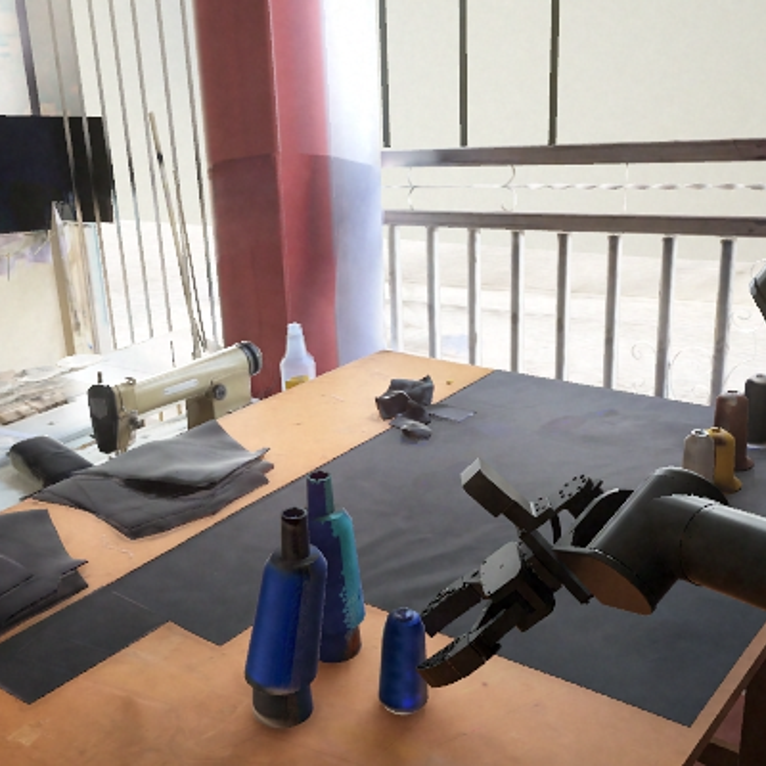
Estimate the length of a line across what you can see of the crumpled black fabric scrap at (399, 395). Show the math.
Real size ≈ 13.0 cm
Edge pixels: (375, 405), (432, 383)
Apparent size = √((432 - 375)² + (405 - 383)²) = 61 px
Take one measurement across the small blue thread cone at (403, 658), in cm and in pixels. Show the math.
Real size ≈ 11.3 cm
Edge pixels: (403, 607), (403, 714)
Apparent size = 714 - 607 = 107 px
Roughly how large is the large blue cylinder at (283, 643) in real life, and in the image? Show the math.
Real size ≈ 24.3 cm
Edge pixels: (274, 727), (298, 507)
Apparent size = √((298 - 274)² + (727 - 507)²) = 221 px
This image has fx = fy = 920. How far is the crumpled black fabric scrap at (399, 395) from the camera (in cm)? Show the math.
Depth = focal length × real size / apparent size = 920 × 13.0 / 61 = 196.1 cm
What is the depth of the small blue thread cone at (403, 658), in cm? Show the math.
Depth = focal length × real size / apparent size = 920 × 11.3 / 107 = 97.2 cm
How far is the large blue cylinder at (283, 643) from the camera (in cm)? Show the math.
Depth = focal length × real size / apparent size = 920 × 24.3 / 221 = 101.2 cm
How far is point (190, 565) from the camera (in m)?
1.346
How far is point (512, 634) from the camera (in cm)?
112.4
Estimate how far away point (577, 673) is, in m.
1.045
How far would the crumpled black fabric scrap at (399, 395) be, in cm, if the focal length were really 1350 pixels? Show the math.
Depth = focal length × real size / apparent size = 1350 × 13.0 / 61 = 287.7 cm
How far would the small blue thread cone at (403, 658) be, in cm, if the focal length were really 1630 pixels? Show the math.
Depth = focal length × real size / apparent size = 1630 × 11.3 / 107 = 172.1 cm
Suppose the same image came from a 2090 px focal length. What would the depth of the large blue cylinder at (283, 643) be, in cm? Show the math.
Depth = focal length × real size / apparent size = 2090 × 24.3 / 221 = 229.8 cm
